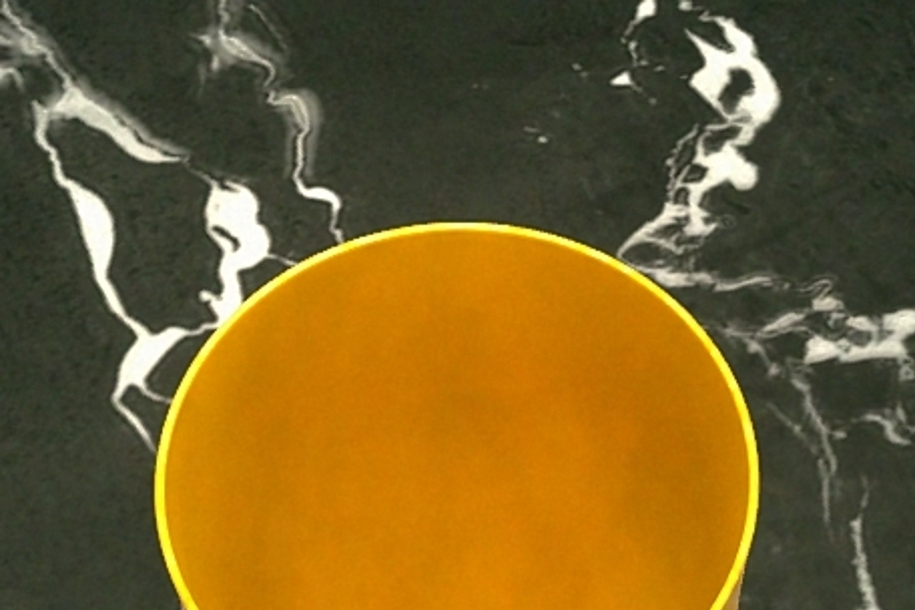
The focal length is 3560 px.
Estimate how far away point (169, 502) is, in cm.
49.4
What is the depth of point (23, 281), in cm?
70.7
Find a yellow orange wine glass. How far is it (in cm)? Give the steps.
Position in the image: (560, 464)
Edge pixels: (155, 496), (757, 496)
Size in pixels = 757 - 155 = 602 px
Actual size ≈ 8.5 cm
Depth = focal length · actual size / size in pixels = 3560 · 8.5 / 602 = 50.3 cm
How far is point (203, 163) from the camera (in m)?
0.721
